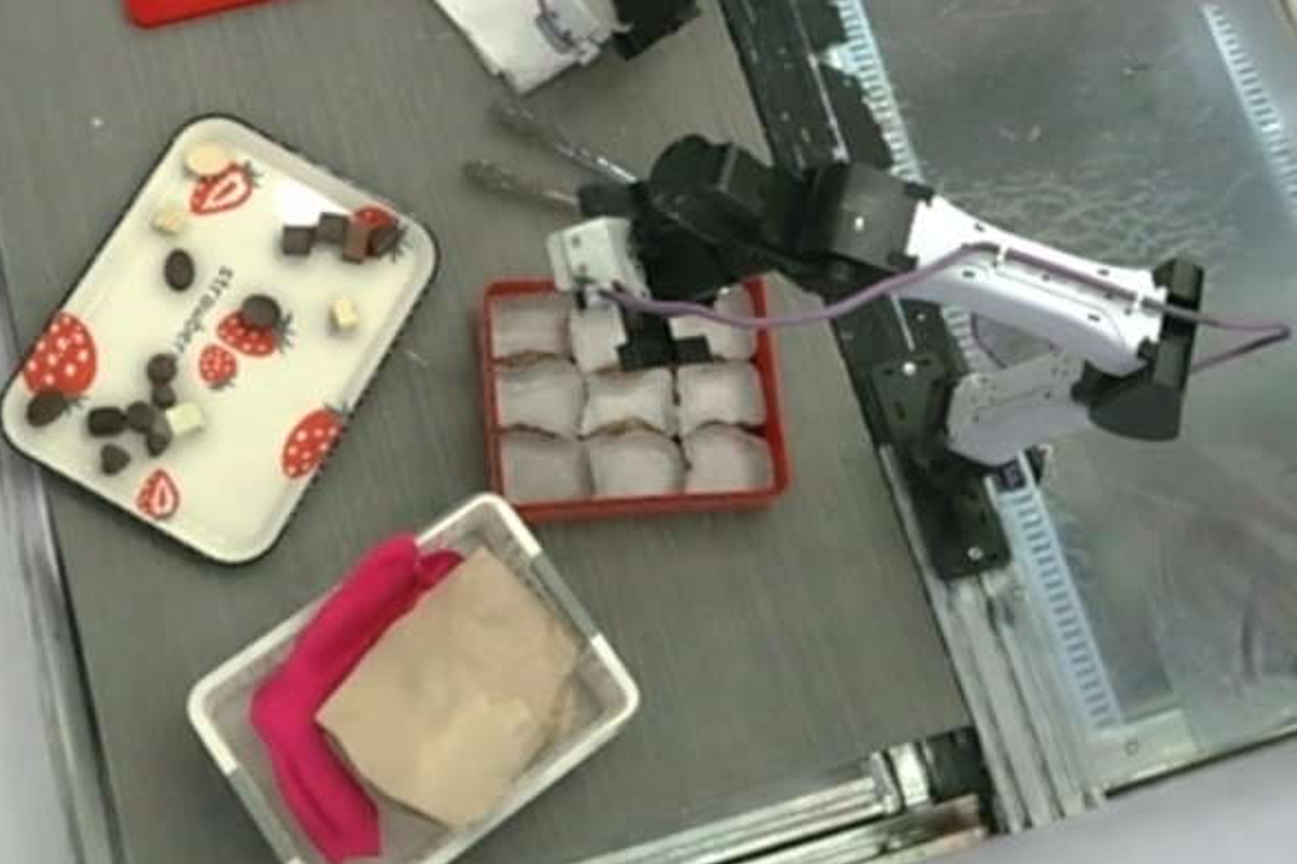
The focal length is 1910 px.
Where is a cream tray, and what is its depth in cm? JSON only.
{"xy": [275, 462], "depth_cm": 161.2}
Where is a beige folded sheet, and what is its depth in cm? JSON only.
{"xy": [478, 639], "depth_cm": 150.1}
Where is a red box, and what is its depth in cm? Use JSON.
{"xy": [756, 359], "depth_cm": 170.4}
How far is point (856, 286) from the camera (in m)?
1.256
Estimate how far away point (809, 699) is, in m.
1.608
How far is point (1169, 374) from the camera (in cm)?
125.1
